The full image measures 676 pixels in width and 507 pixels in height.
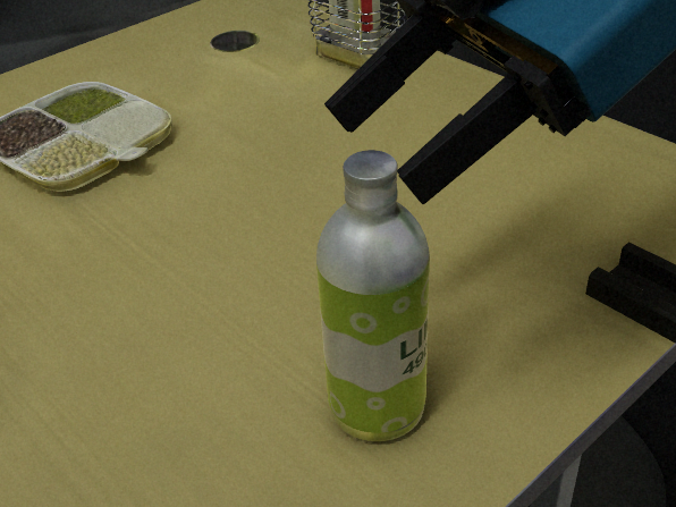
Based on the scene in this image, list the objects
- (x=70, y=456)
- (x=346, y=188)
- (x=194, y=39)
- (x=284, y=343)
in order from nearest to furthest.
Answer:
(x=346, y=188) → (x=70, y=456) → (x=284, y=343) → (x=194, y=39)

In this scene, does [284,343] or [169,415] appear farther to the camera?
[284,343]

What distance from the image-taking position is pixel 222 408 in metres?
0.559

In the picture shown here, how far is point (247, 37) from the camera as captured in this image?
1046 mm

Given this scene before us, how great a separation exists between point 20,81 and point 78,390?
528mm

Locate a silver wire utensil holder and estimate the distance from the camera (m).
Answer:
(354, 58), 0.930 m

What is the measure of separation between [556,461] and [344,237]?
20.6 cm

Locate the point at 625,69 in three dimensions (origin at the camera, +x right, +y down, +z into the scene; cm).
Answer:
(13.0, -8.3, 36.9)

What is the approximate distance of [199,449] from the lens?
0.534 metres

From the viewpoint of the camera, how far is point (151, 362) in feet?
1.957

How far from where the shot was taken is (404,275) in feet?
1.459

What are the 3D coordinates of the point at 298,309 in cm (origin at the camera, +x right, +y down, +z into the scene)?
(-3.1, 4.3, 63.3)

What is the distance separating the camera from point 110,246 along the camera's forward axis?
706 millimetres

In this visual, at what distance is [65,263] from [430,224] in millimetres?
315

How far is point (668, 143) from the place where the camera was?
78.9 cm

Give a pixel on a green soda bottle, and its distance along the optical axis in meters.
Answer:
(360,277), 0.442 meters

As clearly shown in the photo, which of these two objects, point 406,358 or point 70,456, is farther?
point 70,456

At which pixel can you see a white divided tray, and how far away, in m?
[86,150], 0.797 m

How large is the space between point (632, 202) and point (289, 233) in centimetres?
30.1

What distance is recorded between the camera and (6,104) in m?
0.919
